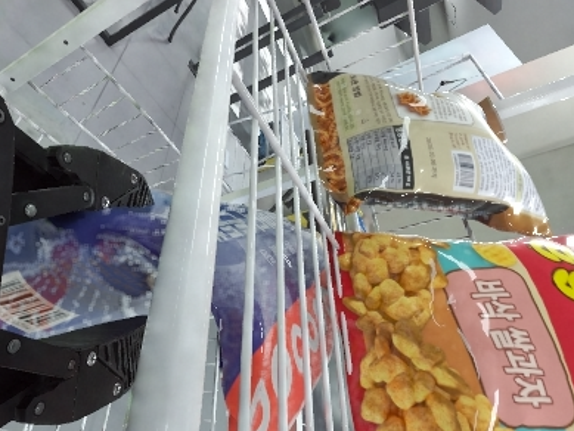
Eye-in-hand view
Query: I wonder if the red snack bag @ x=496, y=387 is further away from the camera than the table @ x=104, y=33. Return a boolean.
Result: False
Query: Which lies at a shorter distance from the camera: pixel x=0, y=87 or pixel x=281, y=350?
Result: Pixel x=281, y=350.
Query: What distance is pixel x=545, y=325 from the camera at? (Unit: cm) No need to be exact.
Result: 17 cm.
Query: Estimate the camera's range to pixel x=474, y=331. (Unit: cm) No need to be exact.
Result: 17 cm.
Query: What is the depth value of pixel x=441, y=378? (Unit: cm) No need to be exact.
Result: 16 cm.
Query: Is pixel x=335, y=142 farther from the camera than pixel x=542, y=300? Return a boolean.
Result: True
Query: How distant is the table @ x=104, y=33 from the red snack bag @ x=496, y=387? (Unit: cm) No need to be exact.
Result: 178 cm.
